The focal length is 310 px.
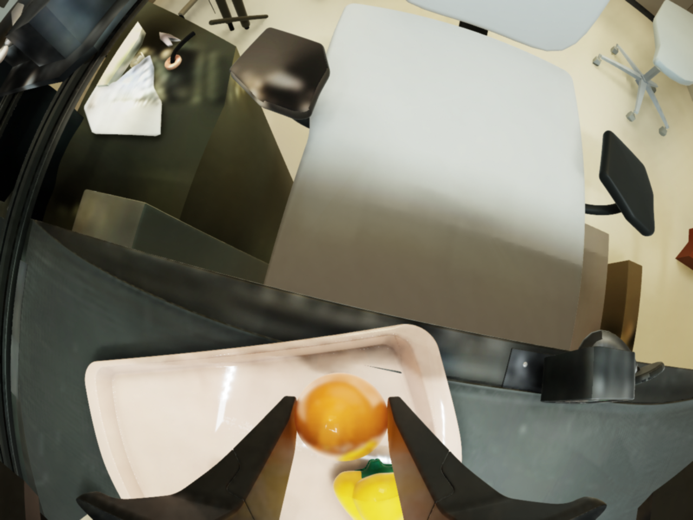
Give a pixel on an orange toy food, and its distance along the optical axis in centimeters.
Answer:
(340, 418), 7.2 centimeters

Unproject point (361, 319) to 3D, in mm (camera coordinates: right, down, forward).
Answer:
(8, 31, 156)

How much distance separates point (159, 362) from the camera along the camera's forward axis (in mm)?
138

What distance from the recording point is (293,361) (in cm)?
15.0

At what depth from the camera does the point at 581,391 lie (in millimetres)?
107

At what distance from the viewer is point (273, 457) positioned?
0.071 meters

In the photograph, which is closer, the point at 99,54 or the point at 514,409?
the point at 514,409

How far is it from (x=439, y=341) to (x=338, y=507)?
11.5cm

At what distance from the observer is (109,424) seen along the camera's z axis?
13.7 centimetres

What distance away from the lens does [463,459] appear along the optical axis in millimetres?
145

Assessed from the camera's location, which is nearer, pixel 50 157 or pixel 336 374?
pixel 336 374

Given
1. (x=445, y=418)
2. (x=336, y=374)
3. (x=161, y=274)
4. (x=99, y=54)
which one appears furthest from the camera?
(x=99, y=54)

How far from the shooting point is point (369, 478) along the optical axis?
0.415ft

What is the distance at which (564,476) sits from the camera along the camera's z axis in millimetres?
140

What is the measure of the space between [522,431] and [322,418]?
0.494 feet

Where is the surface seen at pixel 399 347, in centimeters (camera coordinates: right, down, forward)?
(2.6, 4.3, 14.7)

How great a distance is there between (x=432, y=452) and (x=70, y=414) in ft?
0.827

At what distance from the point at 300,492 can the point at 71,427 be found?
184 millimetres
